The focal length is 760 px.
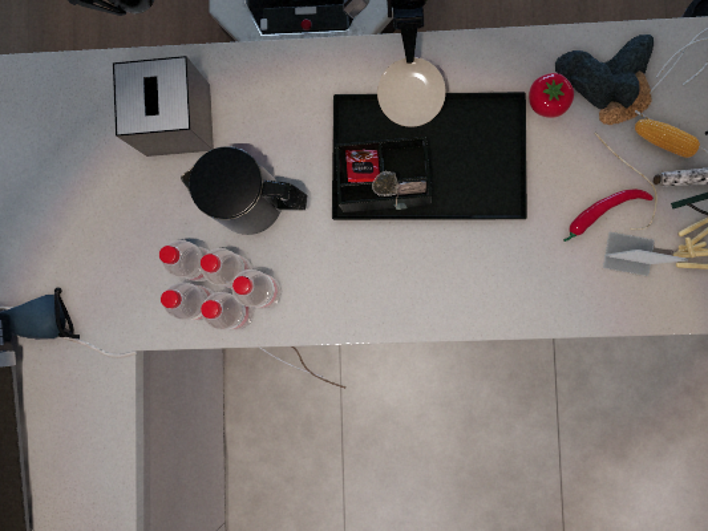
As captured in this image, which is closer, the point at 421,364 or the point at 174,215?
the point at 174,215

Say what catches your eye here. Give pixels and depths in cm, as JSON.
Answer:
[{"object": "pale saucer", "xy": [401, 81], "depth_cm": 132.5}, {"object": "black kettle", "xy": [234, 195], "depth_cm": 125.5}]

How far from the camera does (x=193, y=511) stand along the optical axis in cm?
180.1

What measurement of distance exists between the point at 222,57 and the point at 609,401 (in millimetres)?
1393

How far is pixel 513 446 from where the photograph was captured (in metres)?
2.123

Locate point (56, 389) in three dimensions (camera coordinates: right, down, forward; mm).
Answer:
(-555, 232, 1437)

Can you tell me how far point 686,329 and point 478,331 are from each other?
0.367 meters

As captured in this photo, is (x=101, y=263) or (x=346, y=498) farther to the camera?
(x=346, y=498)

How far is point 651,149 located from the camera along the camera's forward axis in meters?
1.389

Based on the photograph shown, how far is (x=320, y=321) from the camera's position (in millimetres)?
1409

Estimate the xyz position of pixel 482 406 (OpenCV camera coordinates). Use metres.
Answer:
(0.362, 0.397, 2.139)

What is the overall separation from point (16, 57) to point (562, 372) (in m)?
1.560

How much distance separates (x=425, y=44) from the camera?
144.0 centimetres

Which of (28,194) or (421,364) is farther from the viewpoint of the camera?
(421,364)

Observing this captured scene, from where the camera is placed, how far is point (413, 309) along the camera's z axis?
4.584 feet

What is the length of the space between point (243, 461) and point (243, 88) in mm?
1152

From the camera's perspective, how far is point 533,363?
2139 millimetres

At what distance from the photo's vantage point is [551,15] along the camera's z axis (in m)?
2.223
